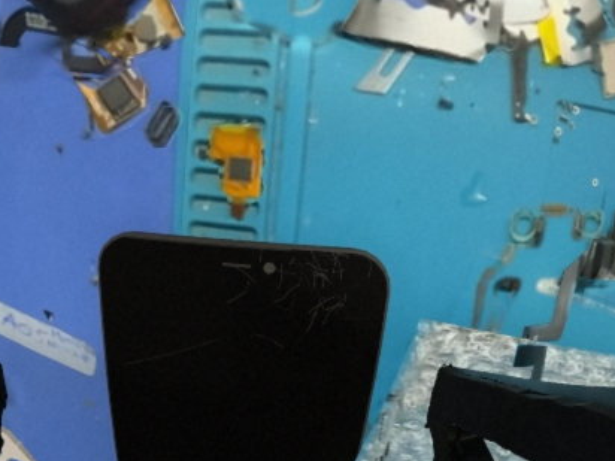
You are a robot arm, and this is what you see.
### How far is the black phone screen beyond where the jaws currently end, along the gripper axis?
2.6 centimeters

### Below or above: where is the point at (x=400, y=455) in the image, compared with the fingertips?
Below

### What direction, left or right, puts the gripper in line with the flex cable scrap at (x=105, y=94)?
Left

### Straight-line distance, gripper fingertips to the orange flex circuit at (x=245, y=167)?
5.2 centimeters

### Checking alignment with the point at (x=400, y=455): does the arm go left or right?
Right

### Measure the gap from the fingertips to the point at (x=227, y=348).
2.7 centimeters

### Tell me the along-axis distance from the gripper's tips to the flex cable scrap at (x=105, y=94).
3.5 centimeters

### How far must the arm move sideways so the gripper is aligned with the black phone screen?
Right by 0.5 centimeters

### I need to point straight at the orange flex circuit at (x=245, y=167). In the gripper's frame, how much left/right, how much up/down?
Right by 0.7 centimeters, up by 4.3 centimeters

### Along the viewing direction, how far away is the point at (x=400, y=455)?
10.8 centimeters

